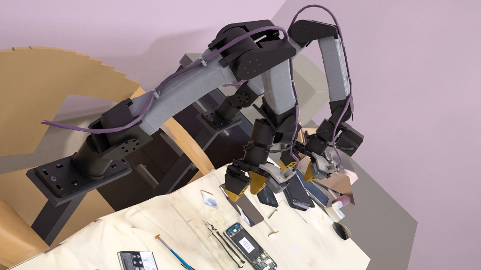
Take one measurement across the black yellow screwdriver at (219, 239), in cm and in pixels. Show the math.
Actual size ≈ 13.0 cm
Endpoints: (203, 220), (243, 266)
Apparent size = √((243 − 203)² + (266 − 220)²) = 61 px
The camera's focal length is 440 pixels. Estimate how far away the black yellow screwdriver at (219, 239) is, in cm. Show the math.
Distance = focal length × actual size ÷ apparent size = 440 × 13.0 ÷ 61 = 93.8 cm
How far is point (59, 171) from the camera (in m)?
0.788
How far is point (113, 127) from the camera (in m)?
0.786
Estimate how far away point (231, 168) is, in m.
1.035
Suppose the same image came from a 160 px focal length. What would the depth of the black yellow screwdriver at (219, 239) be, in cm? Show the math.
Distance = focal length × actual size ÷ apparent size = 160 × 13.0 ÷ 61 = 34.1 cm
